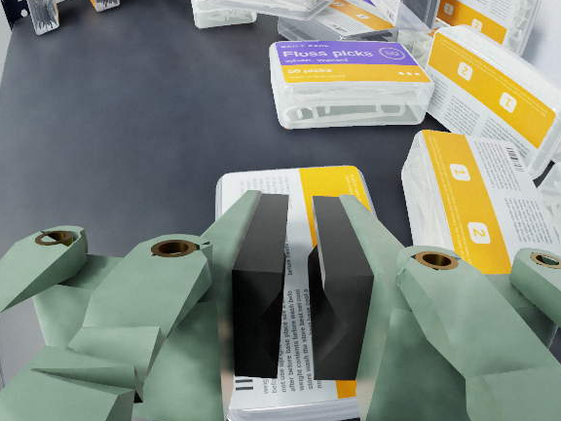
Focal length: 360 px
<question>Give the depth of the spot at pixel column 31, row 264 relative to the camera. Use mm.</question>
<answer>38 millimetres.</answer>
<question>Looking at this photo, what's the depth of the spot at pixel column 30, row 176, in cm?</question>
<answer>It's about 17.4 centimetres away.</answer>
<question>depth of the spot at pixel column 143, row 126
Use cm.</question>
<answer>Approximately 19.8 centimetres.</answer>
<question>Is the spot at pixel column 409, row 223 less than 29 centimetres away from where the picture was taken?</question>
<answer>Yes</answer>
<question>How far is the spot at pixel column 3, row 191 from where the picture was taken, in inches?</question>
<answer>Roughly 6.6 inches.</answer>
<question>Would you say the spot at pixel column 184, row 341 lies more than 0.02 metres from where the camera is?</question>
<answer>Yes</answer>
